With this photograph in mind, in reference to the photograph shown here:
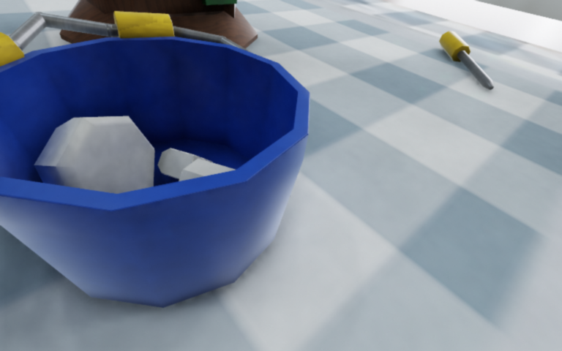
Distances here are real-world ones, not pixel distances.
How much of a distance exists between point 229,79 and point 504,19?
586 mm

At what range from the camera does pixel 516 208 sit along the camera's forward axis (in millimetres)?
119

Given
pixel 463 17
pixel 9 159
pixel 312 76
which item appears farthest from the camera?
pixel 463 17

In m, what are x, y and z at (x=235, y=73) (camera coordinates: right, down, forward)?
(-0.016, -0.037, 0.103)

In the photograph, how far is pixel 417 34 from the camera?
327 millimetres

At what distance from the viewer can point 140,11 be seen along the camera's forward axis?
0.180 m

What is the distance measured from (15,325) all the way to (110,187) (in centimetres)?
3.8

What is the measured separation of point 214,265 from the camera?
68 millimetres

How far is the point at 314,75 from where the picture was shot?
0.201 m

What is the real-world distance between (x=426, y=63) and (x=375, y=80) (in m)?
0.079

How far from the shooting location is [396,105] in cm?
18.0

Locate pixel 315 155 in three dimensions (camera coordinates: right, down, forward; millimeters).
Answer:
(16, -9, 131)

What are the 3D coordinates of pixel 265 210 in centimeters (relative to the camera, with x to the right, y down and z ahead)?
(-0.4, 0.8, 6.7)

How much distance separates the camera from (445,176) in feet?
0.427

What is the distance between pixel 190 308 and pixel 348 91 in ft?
0.531

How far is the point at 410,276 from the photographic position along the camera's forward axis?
89mm

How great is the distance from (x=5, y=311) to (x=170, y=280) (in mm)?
44

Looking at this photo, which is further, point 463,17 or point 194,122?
point 463,17

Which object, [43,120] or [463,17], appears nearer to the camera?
[43,120]

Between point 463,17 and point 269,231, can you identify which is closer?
point 269,231

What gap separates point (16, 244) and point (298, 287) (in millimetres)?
84

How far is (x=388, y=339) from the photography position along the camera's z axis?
0.244 feet

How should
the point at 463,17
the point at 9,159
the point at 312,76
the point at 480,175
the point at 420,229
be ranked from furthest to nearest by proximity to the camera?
1. the point at 463,17
2. the point at 312,76
3. the point at 480,175
4. the point at 420,229
5. the point at 9,159
